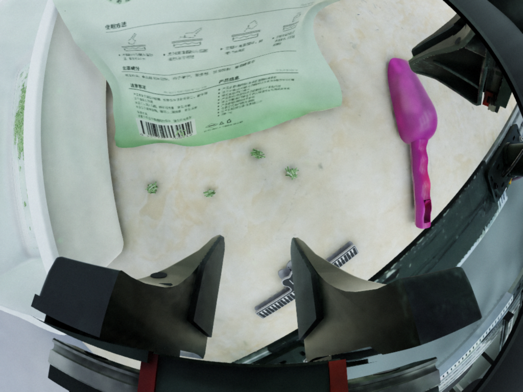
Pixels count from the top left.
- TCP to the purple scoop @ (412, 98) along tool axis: 14.8 cm
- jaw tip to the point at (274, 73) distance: 14.3 cm
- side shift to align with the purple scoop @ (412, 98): 18.1 cm right
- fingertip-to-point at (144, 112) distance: 15.7 cm
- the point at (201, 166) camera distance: 24.6 cm
